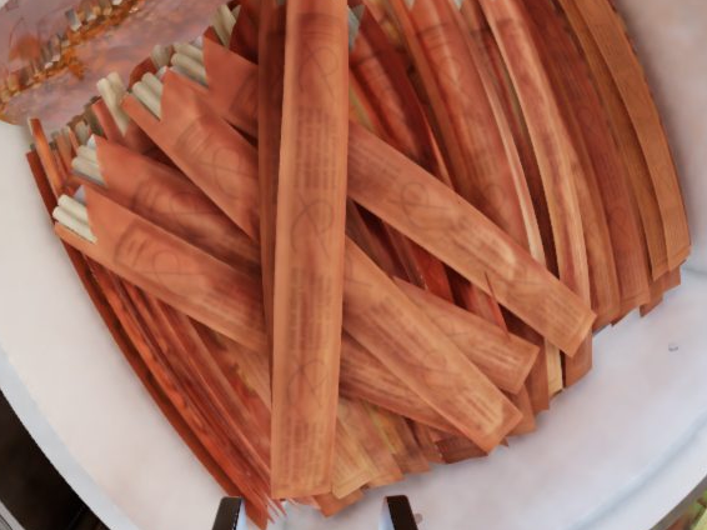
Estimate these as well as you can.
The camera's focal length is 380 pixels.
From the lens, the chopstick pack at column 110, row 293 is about 13 centimeters away.
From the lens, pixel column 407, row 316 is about 15 centimeters away.
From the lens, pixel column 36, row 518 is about 35 centimeters away.
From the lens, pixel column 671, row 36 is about 13 centimeters away.
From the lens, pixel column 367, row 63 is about 14 centimeters away.
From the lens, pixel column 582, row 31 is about 15 centimeters away.
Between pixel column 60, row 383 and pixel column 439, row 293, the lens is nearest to pixel column 60, row 383.
